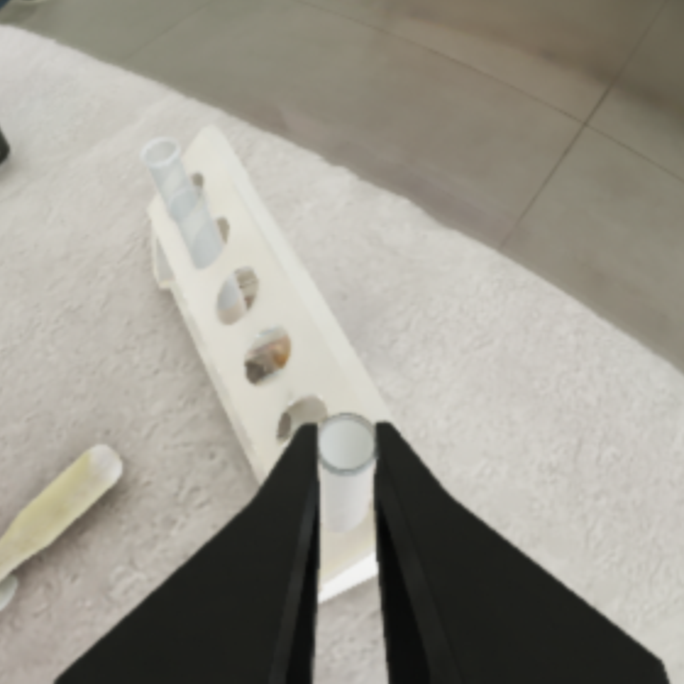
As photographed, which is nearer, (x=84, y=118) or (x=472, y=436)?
(x=472, y=436)

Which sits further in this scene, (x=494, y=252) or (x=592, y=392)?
(x=494, y=252)

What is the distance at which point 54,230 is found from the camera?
24.6 cm

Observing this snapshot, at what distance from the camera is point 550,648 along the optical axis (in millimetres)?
50

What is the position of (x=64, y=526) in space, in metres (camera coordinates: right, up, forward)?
(-0.088, -0.057, 0.178)

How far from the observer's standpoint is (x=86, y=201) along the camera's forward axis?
0.254m

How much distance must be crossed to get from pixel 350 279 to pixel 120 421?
0.098 m

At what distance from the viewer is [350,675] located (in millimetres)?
165

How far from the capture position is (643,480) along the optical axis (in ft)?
0.638

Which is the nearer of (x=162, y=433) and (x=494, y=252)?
(x=162, y=433)

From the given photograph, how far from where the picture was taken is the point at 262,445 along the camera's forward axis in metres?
0.160

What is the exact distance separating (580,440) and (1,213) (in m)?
0.259

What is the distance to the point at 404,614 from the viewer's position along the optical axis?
97 mm

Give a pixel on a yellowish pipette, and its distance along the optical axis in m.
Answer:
(98,477), 0.181 m

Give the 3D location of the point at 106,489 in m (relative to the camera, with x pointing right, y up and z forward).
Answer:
(-0.075, -0.046, 0.185)

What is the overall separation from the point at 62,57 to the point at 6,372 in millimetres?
205

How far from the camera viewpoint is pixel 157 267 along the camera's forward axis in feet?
0.723

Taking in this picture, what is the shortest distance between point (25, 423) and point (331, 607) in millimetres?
125
